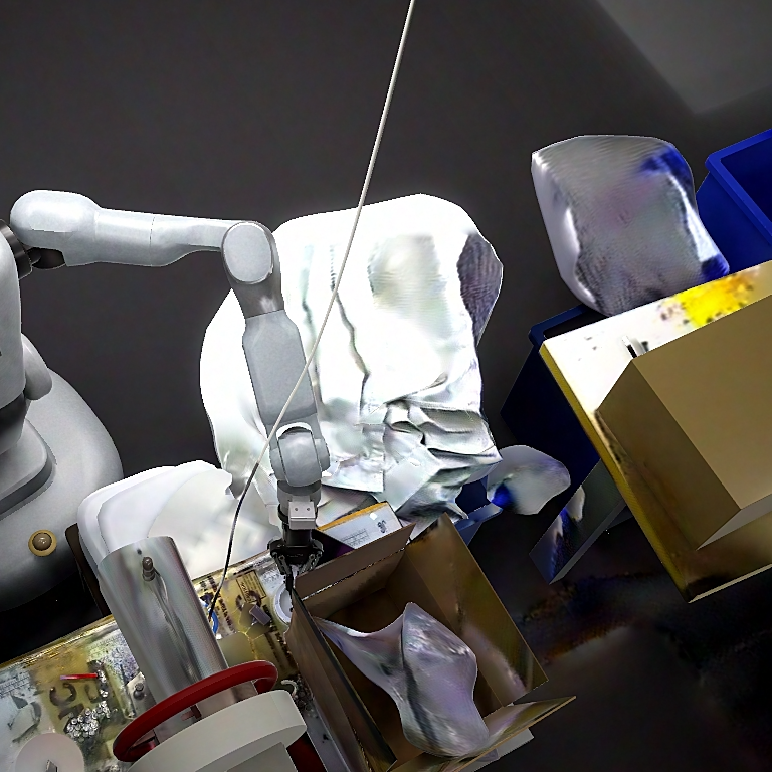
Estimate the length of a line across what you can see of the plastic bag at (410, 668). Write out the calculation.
Physical span ≈ 14.2 cm
Edge pixels: (384, 689), (454, 634)
Span in the image = √((454 − 384)² + (689 − 634)²) = 89 px
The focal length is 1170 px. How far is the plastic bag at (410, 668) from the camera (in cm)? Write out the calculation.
Depth = focal length × physical span ÷ span in the image = 1170 × 14.2 ÷ 89 = 186.7 cm
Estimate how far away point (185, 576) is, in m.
1.77
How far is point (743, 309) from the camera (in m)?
2.21
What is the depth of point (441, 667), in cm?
182.3
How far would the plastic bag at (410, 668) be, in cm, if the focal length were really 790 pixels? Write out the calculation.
Depth = focal length × physical span ÷ span in the image = 790 × 14.2 ÷ 89 = 126.0 cm
